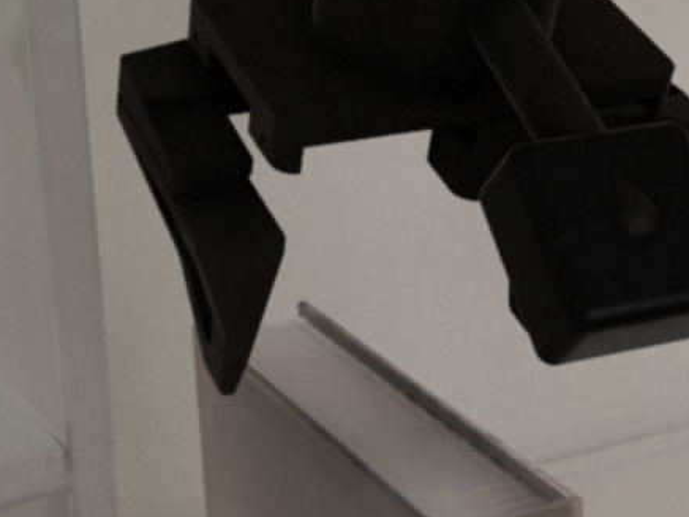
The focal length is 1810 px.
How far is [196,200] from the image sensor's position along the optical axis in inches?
16.37

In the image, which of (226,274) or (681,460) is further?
(681,460)

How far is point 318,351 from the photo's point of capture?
0.551m

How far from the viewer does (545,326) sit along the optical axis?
1.179 feet

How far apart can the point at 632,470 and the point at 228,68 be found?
0.552m

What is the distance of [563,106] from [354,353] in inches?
7.34

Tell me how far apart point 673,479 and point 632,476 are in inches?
1.05

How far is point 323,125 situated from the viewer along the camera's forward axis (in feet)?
1.296

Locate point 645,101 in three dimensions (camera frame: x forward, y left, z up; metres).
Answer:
(0.437, -0.072, 0.037)

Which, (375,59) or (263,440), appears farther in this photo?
(263,440)

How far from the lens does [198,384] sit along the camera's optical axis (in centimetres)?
57.4

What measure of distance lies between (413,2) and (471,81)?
0.96 inches

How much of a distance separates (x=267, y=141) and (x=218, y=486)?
0.199m

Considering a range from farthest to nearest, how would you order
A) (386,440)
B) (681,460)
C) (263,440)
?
1. (681,460)
2. (263,440)
3. (386,440)

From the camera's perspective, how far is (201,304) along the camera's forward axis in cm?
46.5

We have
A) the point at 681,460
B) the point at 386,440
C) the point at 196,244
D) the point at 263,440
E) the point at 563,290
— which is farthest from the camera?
the point at 681,460

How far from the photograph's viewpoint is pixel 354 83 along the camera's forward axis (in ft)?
1.343

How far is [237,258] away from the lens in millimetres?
407

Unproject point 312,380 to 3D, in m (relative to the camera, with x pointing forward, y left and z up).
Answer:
(0.530, 0.010, -0.036)

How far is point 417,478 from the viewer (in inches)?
18.32

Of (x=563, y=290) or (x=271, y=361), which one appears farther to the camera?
(x=271, y=361)

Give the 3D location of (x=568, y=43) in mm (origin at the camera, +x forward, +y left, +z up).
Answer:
(434, -53, 51)
